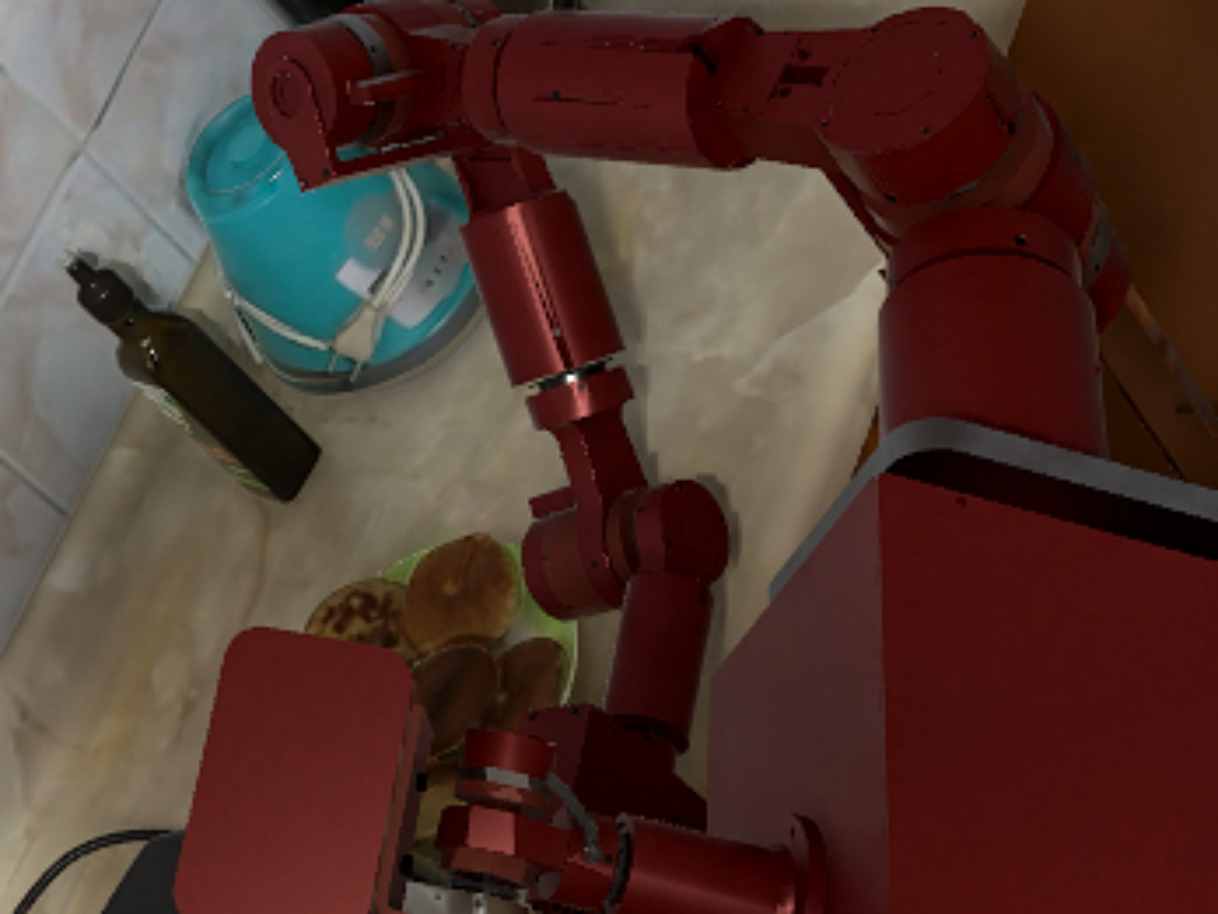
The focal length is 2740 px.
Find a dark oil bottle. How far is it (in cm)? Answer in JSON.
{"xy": [271, 457], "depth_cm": 175.8}
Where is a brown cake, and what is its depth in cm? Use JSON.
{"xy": [439, 611], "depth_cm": 161.5}
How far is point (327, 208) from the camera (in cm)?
173.7
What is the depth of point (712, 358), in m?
1.645
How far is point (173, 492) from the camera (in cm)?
184.1
